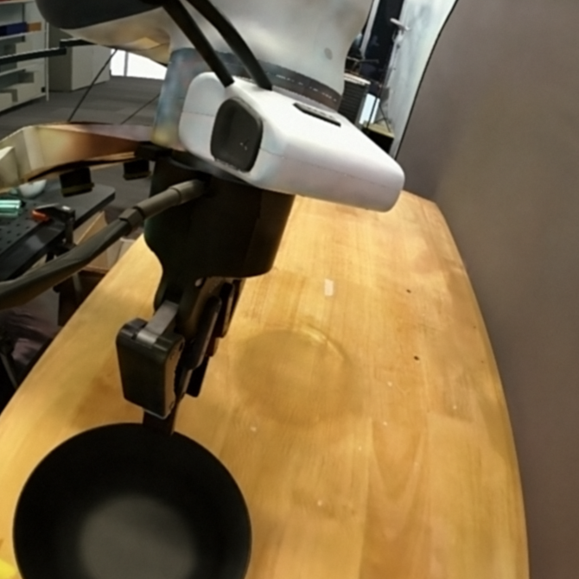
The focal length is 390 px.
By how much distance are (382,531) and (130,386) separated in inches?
11.07

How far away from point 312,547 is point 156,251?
0.279 m

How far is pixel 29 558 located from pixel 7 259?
50.4cm

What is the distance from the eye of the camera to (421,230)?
0.868 metres

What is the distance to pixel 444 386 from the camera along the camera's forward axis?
1.599 feet

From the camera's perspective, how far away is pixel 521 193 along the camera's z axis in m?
0.627

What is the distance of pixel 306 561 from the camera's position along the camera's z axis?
273 mm

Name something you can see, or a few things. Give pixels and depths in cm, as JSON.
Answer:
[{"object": "black bowl", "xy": [171, 540], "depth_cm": 25.5}]

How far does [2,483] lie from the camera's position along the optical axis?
243mm

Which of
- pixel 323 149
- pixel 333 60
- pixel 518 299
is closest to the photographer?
pixel 323 149

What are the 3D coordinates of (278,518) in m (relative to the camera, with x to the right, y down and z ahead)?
(-0.005, 0.202, 0.299)

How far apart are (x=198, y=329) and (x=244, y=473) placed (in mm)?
187

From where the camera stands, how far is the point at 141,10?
13.4 centimetres

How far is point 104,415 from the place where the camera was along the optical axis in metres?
0.332

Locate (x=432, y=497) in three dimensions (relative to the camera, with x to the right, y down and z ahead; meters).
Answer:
(0.160, 0.214, 0.352)

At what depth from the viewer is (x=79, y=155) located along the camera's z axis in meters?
0.148

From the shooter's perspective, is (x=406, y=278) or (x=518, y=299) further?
(x=406, y=278)
